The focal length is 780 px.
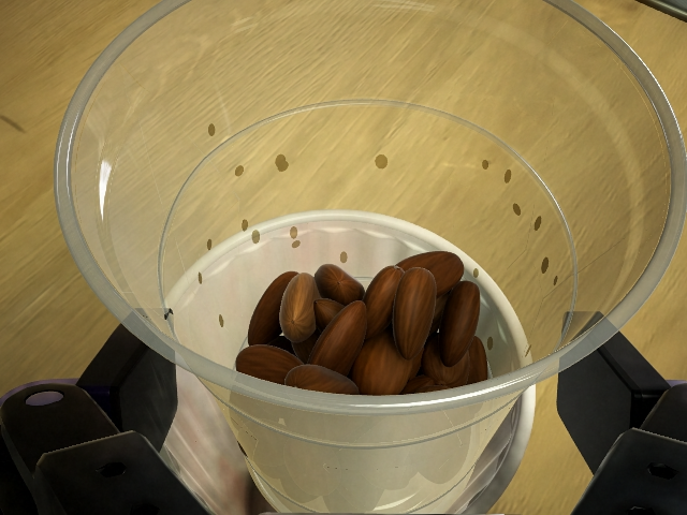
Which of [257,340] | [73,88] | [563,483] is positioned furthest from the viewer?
[73,88]

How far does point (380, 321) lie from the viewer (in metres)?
0.18

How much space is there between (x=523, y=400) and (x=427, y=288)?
0.133ft

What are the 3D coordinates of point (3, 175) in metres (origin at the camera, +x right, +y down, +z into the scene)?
(-0.161, -0.039, 0.370)

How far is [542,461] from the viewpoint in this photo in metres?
0.30

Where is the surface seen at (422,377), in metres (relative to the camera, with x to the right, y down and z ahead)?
(0.019, 0.029, 0.190)

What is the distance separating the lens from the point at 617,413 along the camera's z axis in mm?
118

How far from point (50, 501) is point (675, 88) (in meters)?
0.41

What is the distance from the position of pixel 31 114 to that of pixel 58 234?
79 mm

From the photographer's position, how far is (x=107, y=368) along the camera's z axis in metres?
0.12

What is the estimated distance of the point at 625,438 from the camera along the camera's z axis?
85 mm

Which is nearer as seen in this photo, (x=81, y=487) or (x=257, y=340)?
(x=81, y=487)

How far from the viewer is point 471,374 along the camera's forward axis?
200 mm

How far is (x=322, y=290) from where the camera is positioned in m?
0.19

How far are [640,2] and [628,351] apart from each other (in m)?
0.41

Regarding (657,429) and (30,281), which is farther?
(30,281)

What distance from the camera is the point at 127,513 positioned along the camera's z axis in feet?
0.24

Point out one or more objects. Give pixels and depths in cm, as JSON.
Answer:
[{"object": "almond", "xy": [399, 294], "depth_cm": 17.8}]
